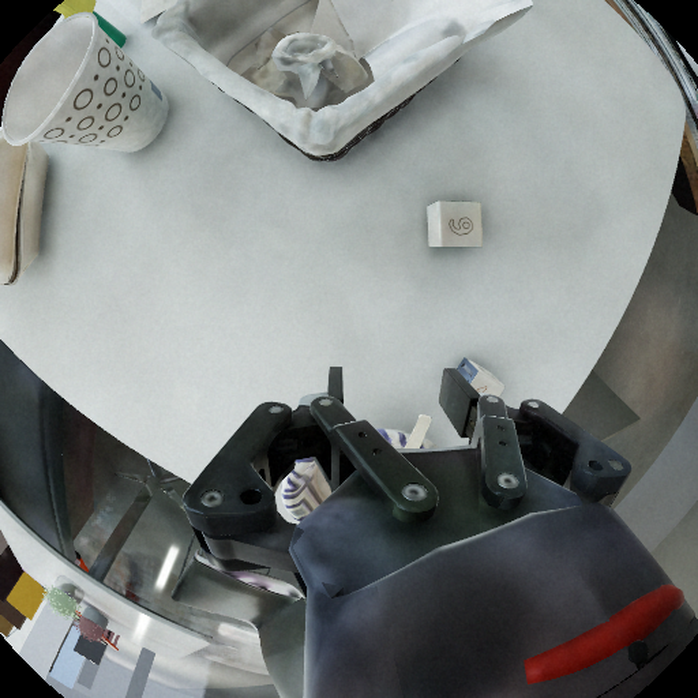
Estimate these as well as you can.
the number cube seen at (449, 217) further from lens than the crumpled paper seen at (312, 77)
Yes.
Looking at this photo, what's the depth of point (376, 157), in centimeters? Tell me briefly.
The depth is 18.9 cm.
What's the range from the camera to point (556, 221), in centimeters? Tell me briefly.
Close to 20.3 cm.
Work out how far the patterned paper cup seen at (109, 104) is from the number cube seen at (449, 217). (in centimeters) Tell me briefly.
I get 22.6 cm.
